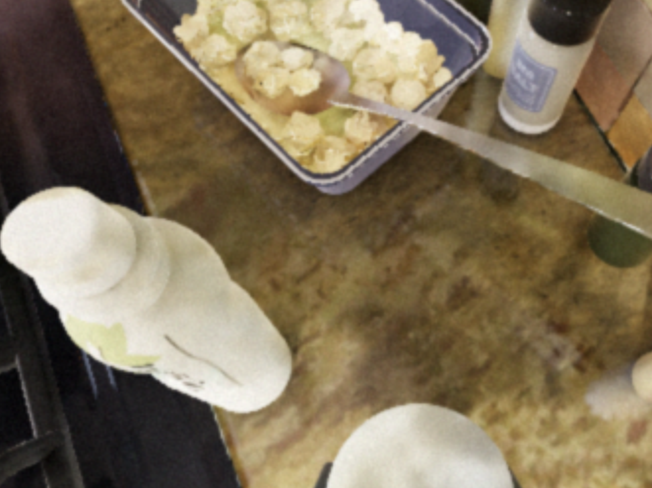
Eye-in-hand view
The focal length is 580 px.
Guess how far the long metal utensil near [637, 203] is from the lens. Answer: ~23.7 cm
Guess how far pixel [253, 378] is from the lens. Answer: ~26.7 cm
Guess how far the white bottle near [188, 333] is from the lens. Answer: ~18.8 cm
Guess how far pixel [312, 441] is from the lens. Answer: ~31.8 cm
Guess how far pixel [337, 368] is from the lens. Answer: ~33.2 cm
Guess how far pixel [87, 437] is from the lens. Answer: ~34.1 cm
